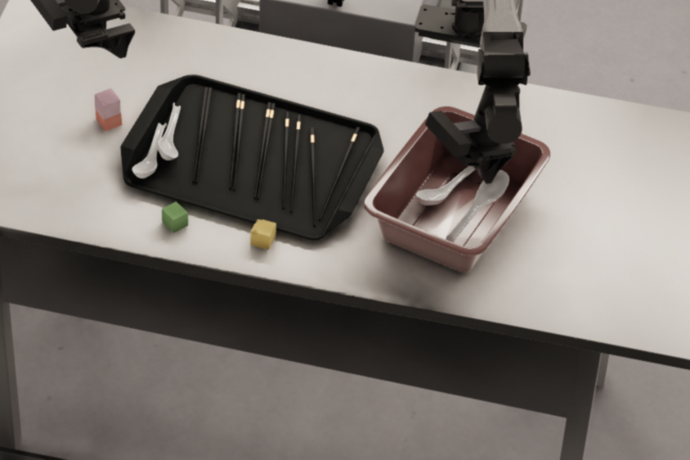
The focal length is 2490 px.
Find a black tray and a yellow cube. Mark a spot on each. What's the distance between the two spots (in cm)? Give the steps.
Black tray: at (329, 141), depth ≈ 438.0 cm
Yellow cube: at (262, 231), depth ≈ 418.4 cm
Gap across the image ≈ 19.4 cm
Depth gap = 438.0 - 418.4 = 19.6 cm
Straight-line distance = √(gap across the image² + depth gap²) = √(19.4² + 19.6²) = 27.6 cm
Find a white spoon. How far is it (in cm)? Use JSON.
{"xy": [499, 181], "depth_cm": 422.2}
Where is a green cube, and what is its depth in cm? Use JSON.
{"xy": [175, 210], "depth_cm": 421.1}
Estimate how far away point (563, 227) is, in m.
4.261
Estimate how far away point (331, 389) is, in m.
4.950
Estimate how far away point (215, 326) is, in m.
4.409
